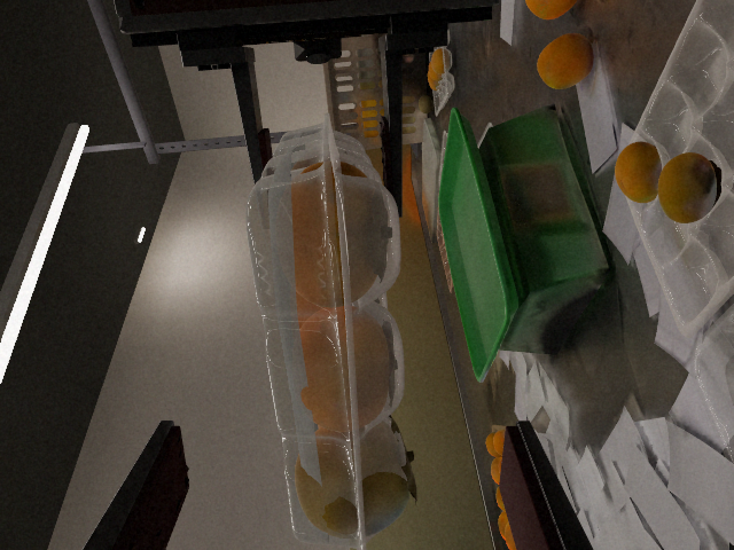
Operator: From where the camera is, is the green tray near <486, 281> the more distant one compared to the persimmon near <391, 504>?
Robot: Yes.
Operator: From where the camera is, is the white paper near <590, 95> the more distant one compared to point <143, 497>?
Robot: Yes.
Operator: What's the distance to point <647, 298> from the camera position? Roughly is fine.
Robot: Roughly 53 cm.
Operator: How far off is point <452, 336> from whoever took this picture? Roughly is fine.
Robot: Its depth is about 169 cm.
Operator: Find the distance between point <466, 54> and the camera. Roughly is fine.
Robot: Approximately 117 cm.
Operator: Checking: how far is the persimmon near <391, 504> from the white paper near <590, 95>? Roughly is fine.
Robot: 52 cm or so.
